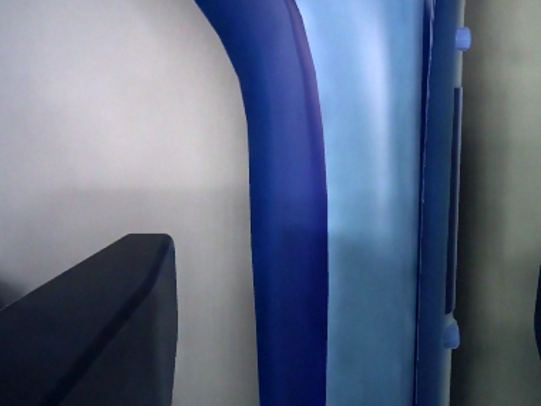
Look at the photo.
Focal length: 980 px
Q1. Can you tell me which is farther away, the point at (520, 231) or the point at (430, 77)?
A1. point at (520, 231)

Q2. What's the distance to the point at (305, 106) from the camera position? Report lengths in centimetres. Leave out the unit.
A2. 10.4

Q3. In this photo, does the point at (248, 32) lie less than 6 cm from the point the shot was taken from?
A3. No

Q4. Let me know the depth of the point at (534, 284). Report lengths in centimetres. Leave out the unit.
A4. 12.7

